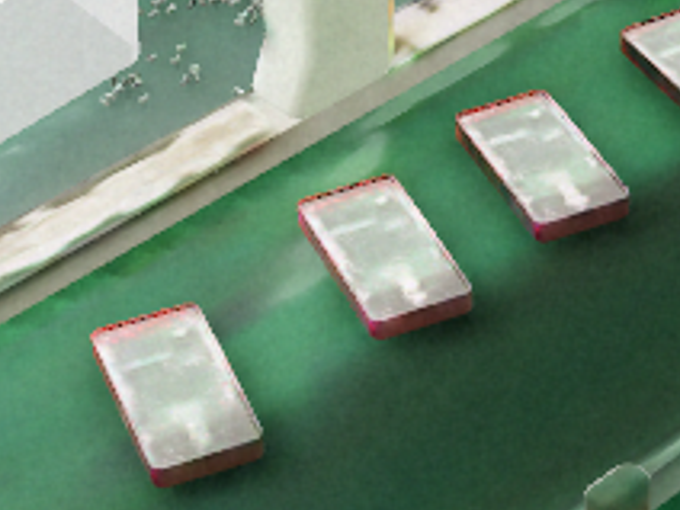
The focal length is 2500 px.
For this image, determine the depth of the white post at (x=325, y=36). 1.45 m
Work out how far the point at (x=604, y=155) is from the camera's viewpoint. 1.47 m
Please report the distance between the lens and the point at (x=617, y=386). 1.31 m
